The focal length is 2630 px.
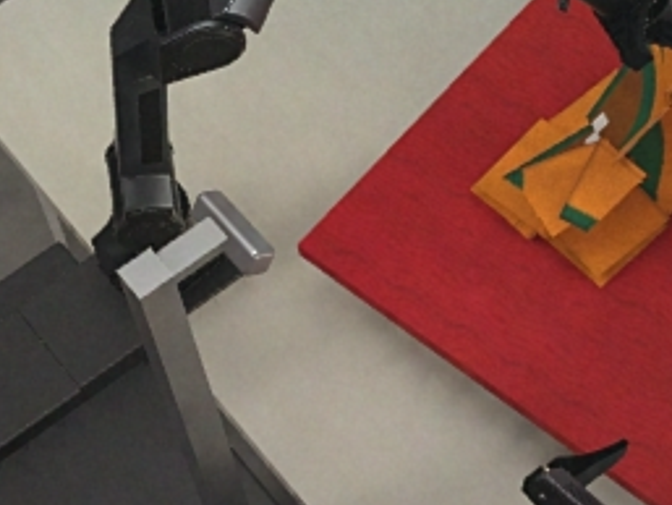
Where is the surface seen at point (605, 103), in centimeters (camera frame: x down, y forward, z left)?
(-13.1, 231.3, -23.6)

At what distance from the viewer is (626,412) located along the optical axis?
2270mm

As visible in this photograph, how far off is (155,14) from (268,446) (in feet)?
1.46

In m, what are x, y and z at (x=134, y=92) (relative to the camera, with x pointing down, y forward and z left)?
(-0.132, 2.181, 0.167)

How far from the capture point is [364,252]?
93.48 inches

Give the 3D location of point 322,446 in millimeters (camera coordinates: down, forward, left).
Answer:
(174, 2372, 12)

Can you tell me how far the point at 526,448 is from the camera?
2.35 meters

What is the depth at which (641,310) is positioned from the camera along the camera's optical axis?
2.32 meters

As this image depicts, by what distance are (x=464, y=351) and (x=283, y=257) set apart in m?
0.24

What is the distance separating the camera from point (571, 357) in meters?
2.30

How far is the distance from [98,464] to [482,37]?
0.56m

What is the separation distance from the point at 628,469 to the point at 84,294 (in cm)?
55.0

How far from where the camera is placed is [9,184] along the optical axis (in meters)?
3.43

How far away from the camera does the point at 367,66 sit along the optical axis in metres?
2.57

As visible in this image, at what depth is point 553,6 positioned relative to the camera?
8.150ft

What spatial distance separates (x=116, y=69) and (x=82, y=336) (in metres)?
0.37

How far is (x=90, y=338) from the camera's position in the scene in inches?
96.04
